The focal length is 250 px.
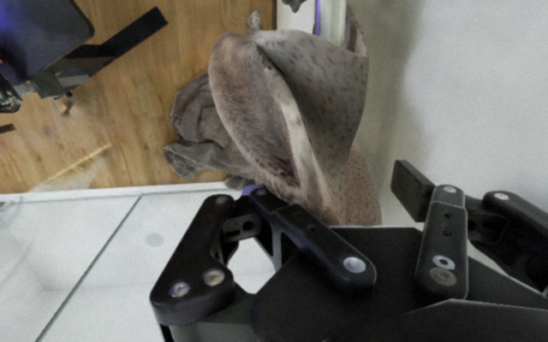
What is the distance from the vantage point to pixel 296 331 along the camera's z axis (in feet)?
0.20

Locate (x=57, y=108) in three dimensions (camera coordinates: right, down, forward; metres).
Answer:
(-1.020, -0.297, 1.194)

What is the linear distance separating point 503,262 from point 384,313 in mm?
78

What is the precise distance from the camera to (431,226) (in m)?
0.09

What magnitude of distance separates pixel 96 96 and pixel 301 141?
142.7cm

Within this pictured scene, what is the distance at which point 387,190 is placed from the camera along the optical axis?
0.24 meters

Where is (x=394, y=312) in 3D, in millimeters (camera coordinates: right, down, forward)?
(31, 37, 66)

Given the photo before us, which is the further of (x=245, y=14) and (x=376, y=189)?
(x=245, y=14)

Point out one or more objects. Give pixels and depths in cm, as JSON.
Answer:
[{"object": "brown towel", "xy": [303, 144], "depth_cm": 8.9}]

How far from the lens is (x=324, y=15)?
0.15 meters

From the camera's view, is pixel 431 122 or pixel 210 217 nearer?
pixel 210 217

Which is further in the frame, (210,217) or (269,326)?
(210,217)

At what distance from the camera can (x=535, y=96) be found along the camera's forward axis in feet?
0.37

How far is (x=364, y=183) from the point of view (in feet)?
0.75

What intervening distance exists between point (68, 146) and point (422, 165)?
5.208 feet

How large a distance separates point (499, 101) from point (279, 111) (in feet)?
0.37

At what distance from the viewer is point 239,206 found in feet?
0.39

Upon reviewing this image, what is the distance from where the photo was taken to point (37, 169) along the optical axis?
131.3cm
